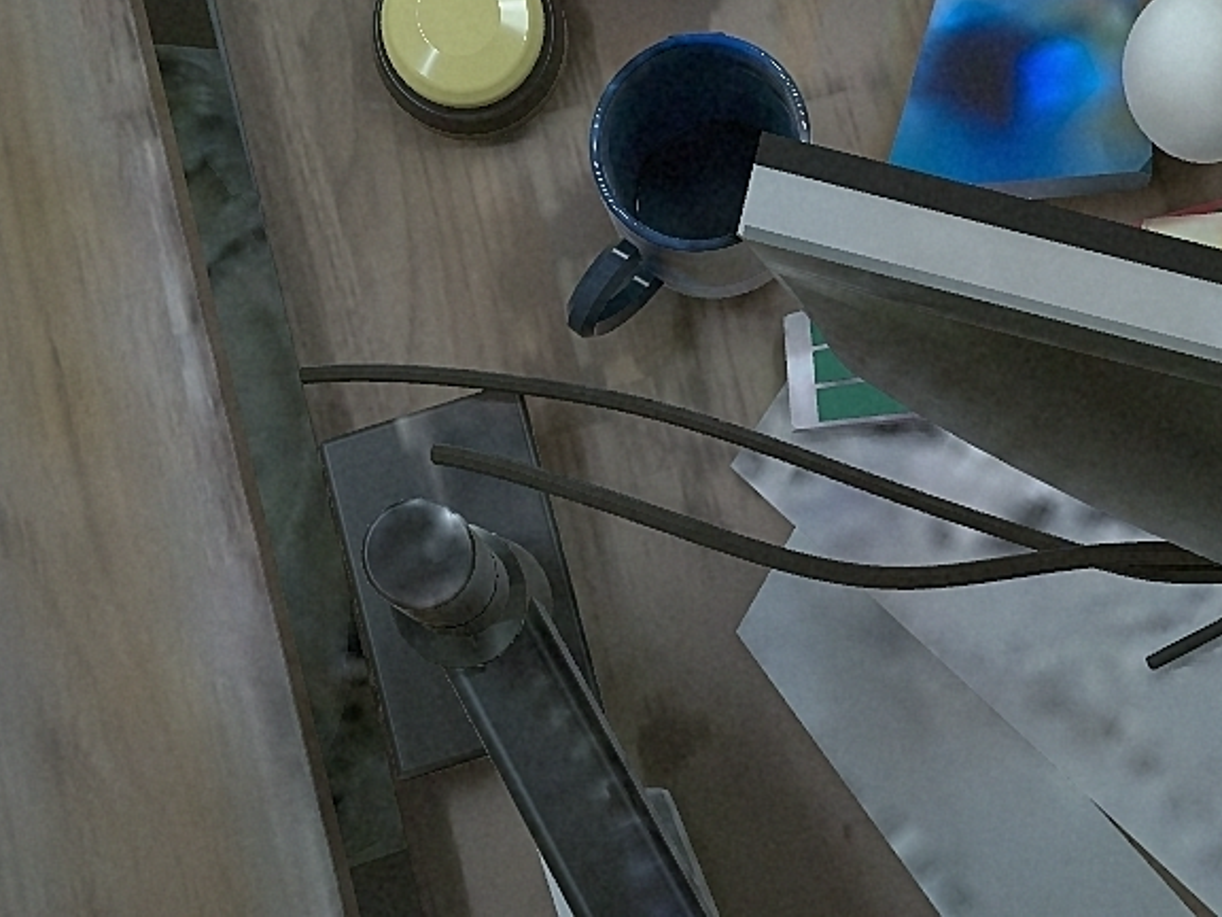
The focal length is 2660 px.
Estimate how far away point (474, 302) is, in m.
1.06
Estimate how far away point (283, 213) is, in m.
1.07
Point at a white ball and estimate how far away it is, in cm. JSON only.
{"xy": [1180, 60], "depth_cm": 98.6}
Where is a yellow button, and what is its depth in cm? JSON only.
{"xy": [455, 49], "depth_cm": 104.4}
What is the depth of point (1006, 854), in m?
1.00
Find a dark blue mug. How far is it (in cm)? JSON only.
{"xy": [692, 196], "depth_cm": 105.9}
